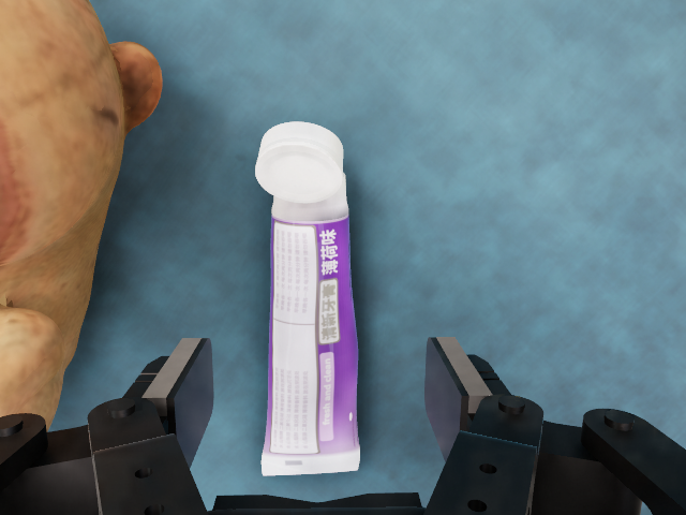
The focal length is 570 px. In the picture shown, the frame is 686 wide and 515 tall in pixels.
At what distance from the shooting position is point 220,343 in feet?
0.911

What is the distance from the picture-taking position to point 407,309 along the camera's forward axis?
277 millimetres

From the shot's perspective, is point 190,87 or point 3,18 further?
point 190,87

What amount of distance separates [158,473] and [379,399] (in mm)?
215

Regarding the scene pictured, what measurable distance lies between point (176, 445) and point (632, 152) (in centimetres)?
25.0

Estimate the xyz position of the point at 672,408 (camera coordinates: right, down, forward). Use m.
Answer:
(0.170, 0.078, 0.295)

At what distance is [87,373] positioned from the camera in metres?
0.279

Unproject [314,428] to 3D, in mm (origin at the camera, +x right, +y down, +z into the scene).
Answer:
(-13, 79, 264)

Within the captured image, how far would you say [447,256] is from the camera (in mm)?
272

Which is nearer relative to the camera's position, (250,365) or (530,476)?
(530,476)

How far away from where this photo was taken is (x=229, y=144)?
0.256m

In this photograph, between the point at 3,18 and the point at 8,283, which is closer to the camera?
the point at 3,18

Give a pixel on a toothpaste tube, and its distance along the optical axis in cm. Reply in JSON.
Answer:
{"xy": [324, 414], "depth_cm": 26.2}

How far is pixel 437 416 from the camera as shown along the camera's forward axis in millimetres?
141

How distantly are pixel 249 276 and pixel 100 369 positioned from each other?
87 millimetres

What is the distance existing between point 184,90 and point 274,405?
0.146 meters

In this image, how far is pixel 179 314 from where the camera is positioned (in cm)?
27.4

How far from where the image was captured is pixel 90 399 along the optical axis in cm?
28.2
